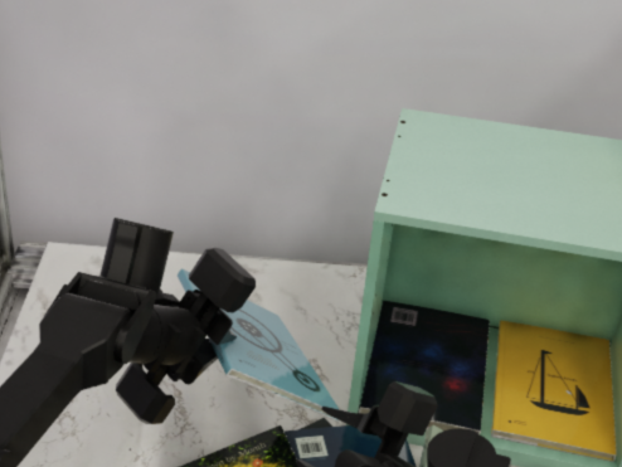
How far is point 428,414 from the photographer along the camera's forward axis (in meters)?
0.959

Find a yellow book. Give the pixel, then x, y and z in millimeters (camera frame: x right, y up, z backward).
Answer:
(573,413), at (332, -229, -1294)

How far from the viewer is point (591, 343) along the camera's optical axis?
4.620 feet

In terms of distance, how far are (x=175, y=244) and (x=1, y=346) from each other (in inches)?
12.42

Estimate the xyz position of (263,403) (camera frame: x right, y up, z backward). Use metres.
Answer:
(-0.064, -0.226, -1.321)

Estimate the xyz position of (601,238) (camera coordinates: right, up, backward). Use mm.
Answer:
(305, -6, -1080)

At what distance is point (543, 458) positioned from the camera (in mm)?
1252

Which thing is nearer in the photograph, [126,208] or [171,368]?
[171,368]

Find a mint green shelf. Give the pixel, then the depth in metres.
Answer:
[494, 257], 1.376 metres

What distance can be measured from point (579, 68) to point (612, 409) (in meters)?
0.463

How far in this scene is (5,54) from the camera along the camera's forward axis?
139.5cm

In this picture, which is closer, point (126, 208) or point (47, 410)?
point (47, 410)

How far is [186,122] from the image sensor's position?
145.9 cm

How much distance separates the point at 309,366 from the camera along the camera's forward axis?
1.135 m

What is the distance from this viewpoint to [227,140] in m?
1.476

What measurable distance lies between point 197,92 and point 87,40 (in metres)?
0.171

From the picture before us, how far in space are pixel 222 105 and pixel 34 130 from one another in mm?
288

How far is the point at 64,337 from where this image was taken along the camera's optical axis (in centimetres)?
79.6

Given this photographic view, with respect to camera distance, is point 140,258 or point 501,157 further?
point 501,157
